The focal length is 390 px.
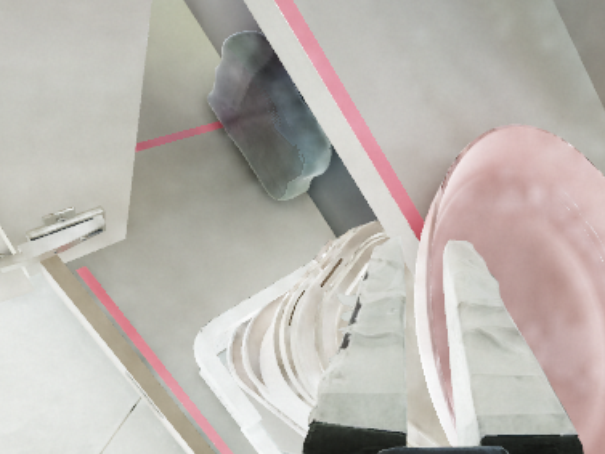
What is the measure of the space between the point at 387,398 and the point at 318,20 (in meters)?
0.163

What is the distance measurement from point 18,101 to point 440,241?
0.232 m

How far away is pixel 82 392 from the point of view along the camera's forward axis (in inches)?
20.37

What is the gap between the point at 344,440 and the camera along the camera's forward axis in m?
0.060

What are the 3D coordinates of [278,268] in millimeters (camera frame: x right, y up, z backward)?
(-22, -70, -603)

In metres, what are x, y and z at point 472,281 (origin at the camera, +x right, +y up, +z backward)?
(0.045, -0.014, -0.094)

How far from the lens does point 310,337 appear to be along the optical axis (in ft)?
0.761

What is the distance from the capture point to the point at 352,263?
0.871ft

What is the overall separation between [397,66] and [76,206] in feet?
1.035

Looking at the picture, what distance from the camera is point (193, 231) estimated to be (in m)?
0.580

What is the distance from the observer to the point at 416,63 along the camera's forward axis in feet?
0.666

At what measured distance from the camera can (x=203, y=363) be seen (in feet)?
1.011

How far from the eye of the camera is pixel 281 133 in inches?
21.44

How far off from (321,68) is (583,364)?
0.191 metres

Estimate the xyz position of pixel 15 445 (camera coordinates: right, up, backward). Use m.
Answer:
(-0.297, -0.246, -0.478)

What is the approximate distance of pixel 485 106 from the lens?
0.218 m
